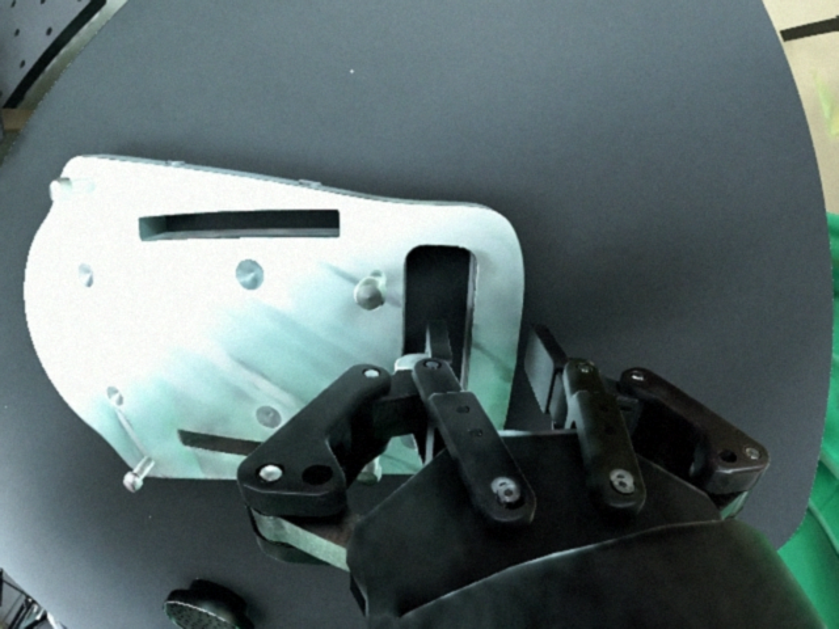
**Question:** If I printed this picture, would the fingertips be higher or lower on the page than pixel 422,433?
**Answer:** Higher

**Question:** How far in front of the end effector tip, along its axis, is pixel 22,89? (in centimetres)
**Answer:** 3 cm

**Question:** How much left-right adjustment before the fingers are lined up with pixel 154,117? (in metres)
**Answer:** Left by 0.16 m

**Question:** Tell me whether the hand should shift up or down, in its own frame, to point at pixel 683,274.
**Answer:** Up

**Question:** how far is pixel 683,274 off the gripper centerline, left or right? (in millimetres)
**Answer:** Right by 108 mm

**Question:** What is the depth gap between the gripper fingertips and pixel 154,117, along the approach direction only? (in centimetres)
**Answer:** 2 cm

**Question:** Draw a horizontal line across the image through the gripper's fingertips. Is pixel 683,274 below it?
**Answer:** No

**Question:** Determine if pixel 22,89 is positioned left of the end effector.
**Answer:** Yes

